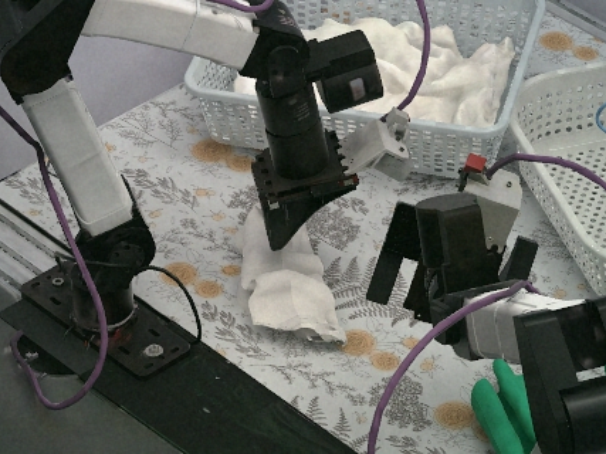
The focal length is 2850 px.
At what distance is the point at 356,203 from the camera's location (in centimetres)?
310.5

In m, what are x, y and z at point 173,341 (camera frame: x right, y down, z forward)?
(-0.132, 0.117, 2.911)

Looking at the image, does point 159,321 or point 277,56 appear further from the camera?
point 159,321

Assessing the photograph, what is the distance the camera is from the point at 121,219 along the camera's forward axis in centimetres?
283.1

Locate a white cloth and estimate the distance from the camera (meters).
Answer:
(274,295), 2.940 meters

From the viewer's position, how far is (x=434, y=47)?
3.222m

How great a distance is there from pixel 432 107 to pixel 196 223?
0.958 feet

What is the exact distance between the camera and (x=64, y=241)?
3055 millimetres

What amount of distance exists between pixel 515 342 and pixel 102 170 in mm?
576

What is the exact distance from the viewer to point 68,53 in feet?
8.782

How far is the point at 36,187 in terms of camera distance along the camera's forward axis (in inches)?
123.22

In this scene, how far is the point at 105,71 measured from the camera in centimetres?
325.7

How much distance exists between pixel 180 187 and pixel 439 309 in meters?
0.665

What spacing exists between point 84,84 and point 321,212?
0.340 meters

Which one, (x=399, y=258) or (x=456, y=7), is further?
(x=456, y=7)

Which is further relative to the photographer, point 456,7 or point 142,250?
point 456,7

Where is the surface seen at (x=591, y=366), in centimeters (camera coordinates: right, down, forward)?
(23.6, 11.5, 233.4)

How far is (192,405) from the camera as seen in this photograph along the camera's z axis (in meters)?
2.846
